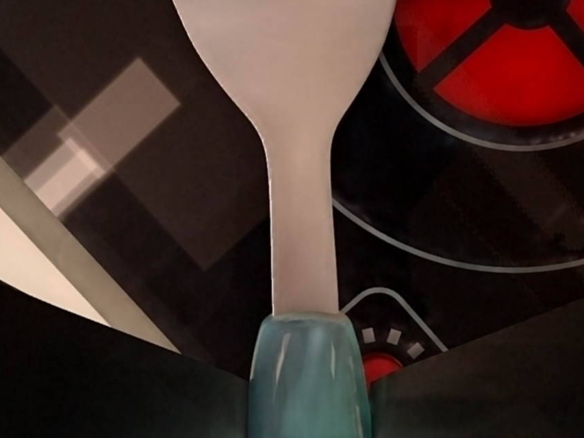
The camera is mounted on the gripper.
For the log: distance between the spot at [285, 301] and the spot at [567, 76] in cm? Tell me briefly.
=> Approximately 6.9 centimeters.
Is the spot at [567, 76] nearer the camera than the spot at [285, 301] is? (yes/no)
=> no
Compute the depth of the spot at [455, 363] in camera coordinates. Report lengths in cm. Tell me briefly.
=> Approximately 3.6 centimeters.
Where along the depth axis is the spot at [434, 278], counting from the camera in cm? Tell me briefly.
=> Looks like 10.5 centimeters.
What's the camera's distance to the spot at [480, 296] in cm? Answer in a sentence.
=> Its depth is about 10.4 centimeters.
From this vantage point, how far off is the spot at [20, 142] in cm? Answer in a sentence.
=> It's about 10.6 centimeters away.
Camera-to-spot at [466, 170] range in cm? Answer in a sentence.
=> It's about 10.2 centimeters away.
How much distance lies between the spot at [20, 142] and the spot at [455, 363], point to point in cm? Answer in a sentence.
=> They're about 9.8 centimeters apart.
